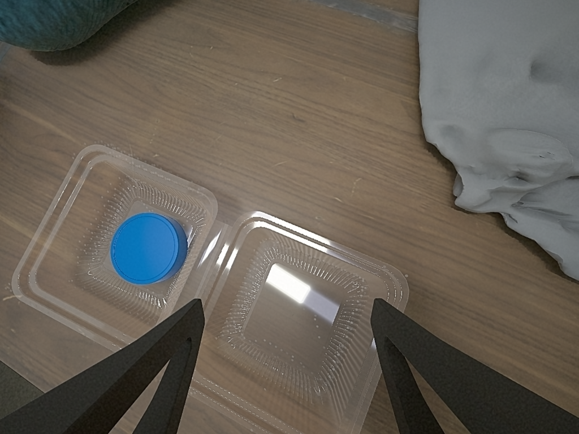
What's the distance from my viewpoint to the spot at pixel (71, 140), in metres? 0.262 m from the camera.
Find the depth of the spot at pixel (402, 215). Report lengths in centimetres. I'd say 21.6 cm.
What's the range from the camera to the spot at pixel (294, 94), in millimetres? I'd say 244 mm.
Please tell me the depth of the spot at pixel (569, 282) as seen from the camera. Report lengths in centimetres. It's about 19.5 cm away.
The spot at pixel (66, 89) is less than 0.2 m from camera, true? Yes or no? no
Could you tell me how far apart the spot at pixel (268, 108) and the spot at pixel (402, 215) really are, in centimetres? Estimated: 16.3 cm.
